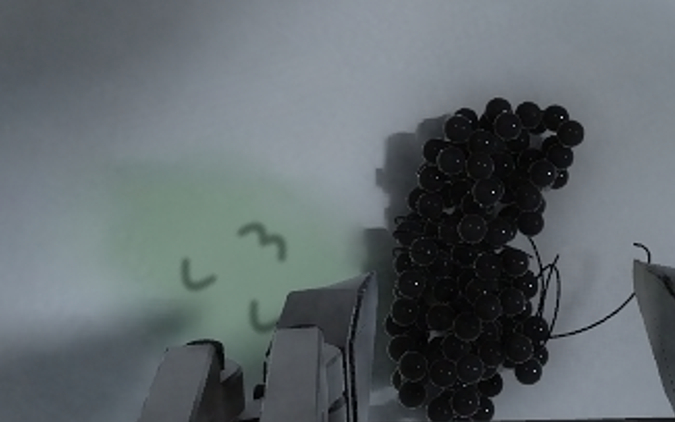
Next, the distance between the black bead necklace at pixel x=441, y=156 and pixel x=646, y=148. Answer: 4.9cm
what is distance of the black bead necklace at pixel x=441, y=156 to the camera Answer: 27.1cm
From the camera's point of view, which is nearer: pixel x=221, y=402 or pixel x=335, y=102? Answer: Pixel x=221, y=402
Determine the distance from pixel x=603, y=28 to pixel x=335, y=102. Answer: 6.3cm
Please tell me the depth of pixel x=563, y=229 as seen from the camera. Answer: 28.6cm
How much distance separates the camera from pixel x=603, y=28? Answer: 28.6cm
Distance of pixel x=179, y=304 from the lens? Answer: 29.4cm
